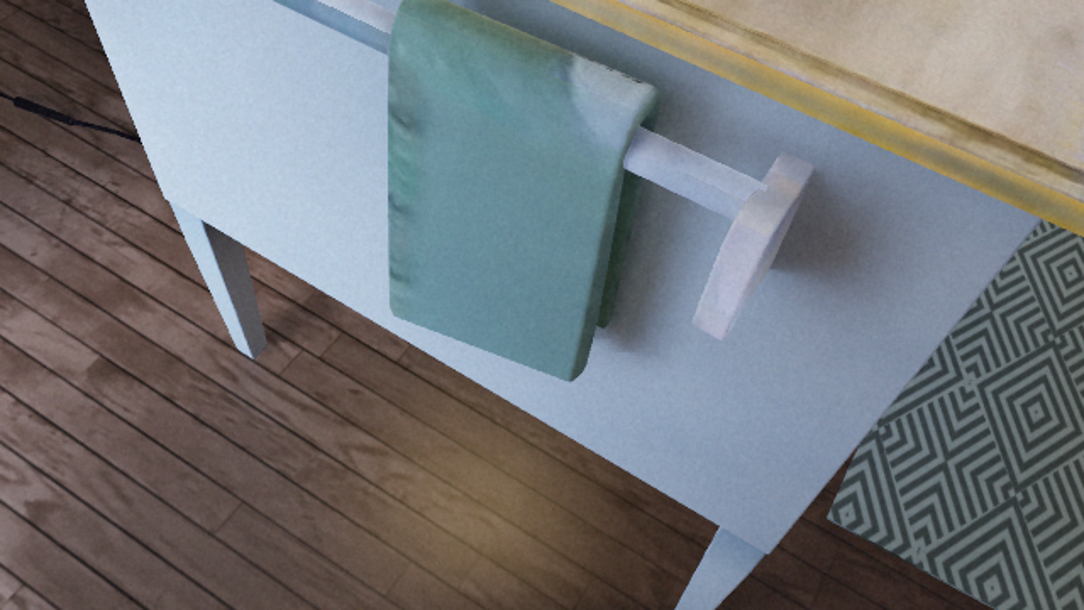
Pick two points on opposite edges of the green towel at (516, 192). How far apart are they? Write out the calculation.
True size ≈ 16.1 cm
Edge pixels: (388, 164), (633, 219)
Apparent size = √((633 − 388)² + (219 − 164)²) = 251 px
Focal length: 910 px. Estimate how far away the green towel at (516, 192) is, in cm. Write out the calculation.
Depth = focal length × true size / apparent size = 910 × 16.1 / 251 = 58.4 cm
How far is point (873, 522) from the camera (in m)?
1.230
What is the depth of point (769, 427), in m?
0.695
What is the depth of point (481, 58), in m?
0.498
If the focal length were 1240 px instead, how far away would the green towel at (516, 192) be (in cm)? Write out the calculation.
Depth = focal length × true size / apparent size = 1240 × 16.1 / 251 = 79.5 cm
